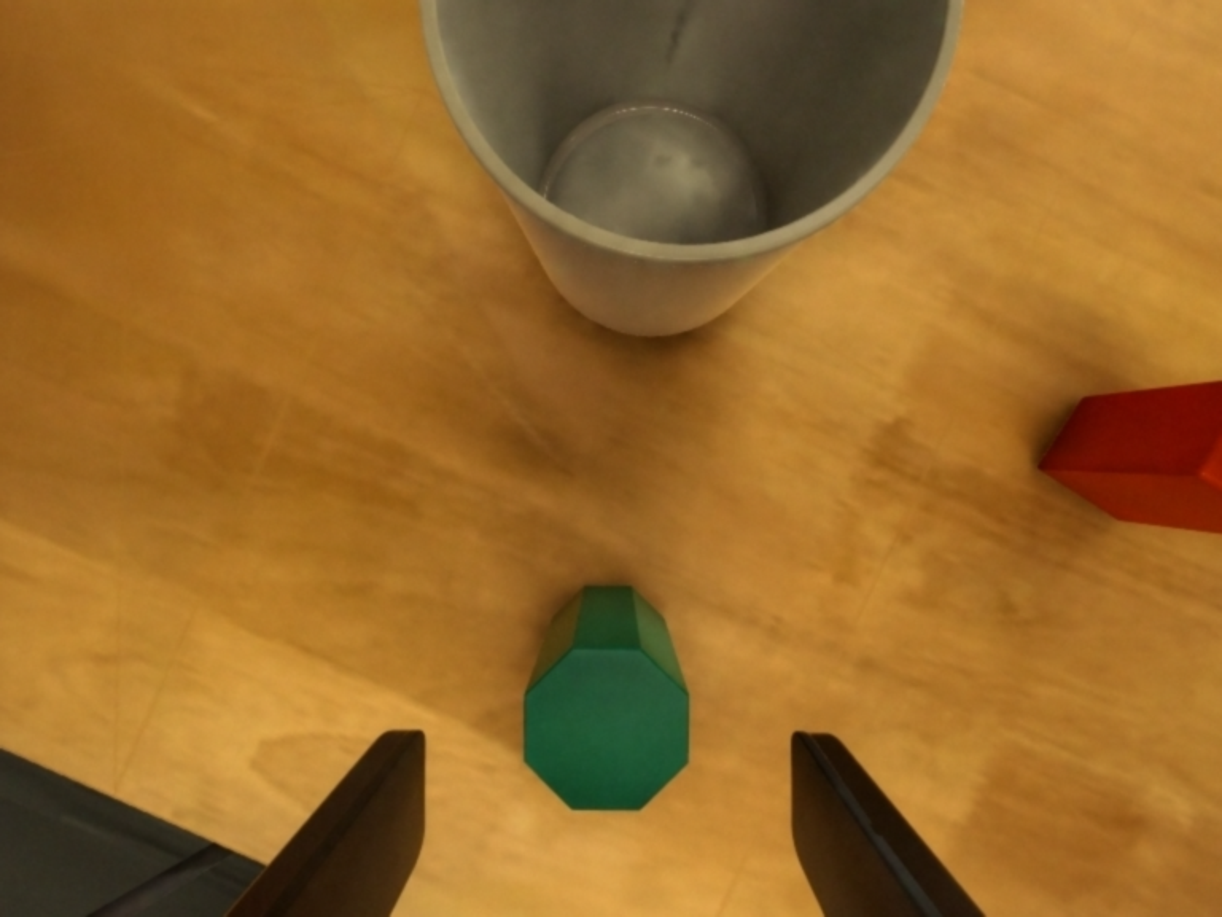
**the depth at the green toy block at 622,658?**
7.9 centimetres

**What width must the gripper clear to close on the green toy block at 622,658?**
3.7 centimetres

